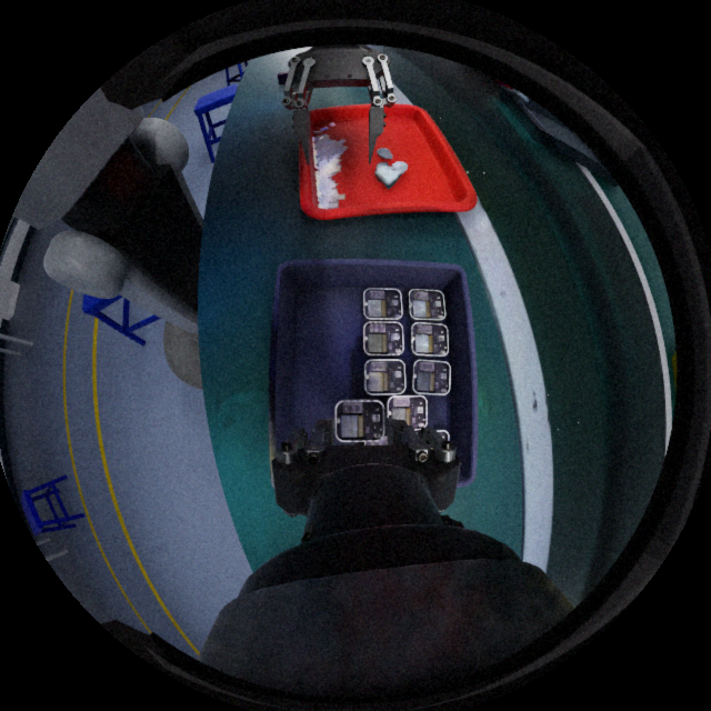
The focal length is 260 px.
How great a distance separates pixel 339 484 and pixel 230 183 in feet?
1.515

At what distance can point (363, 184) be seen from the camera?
31.8cm

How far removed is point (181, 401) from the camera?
38.73 inches

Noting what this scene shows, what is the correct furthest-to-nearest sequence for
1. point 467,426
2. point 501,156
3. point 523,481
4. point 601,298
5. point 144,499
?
point 144,499
point 501,156
point 601,298
point 523,481
point 467,426

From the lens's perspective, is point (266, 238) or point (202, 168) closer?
point (266, 238)

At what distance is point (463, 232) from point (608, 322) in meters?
0.330

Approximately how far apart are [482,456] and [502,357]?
12.6 centimetres

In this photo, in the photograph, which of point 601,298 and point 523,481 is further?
point 601,298

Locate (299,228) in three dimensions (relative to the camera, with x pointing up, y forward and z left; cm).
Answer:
(17.2, 31.0, 7.6)

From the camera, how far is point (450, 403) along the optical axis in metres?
0.272

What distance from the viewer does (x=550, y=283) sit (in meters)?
0.307

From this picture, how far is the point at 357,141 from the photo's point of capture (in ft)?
1.105

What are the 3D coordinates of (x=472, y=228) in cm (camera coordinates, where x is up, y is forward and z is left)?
(18.2, 30.8, -16.7)

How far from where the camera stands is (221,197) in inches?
12.62

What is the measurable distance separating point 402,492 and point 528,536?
1.192ft

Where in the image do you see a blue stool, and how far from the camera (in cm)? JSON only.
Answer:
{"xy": [92, 304], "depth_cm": 58.5}

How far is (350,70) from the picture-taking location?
0.407 ft

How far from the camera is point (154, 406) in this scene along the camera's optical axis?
0.974 meters
